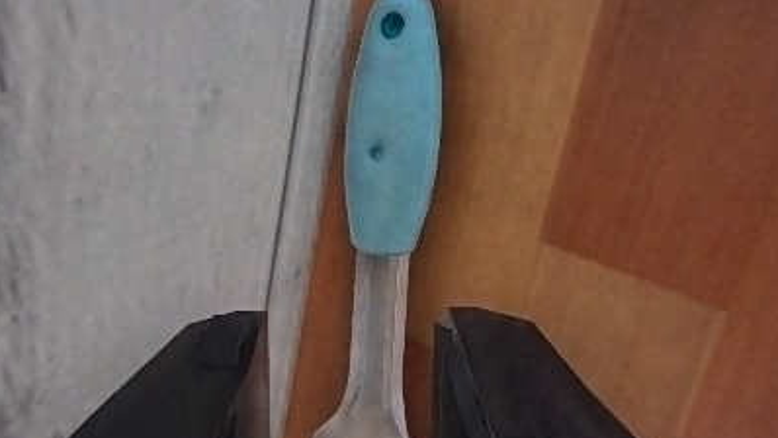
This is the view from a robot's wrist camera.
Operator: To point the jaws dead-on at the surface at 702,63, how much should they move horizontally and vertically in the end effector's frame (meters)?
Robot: 0.052 meters to the right / 0.047 meters up
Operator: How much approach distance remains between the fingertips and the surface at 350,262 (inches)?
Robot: roughly 1.7 inches
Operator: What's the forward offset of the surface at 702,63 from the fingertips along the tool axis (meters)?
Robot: roughly 0.009 meters
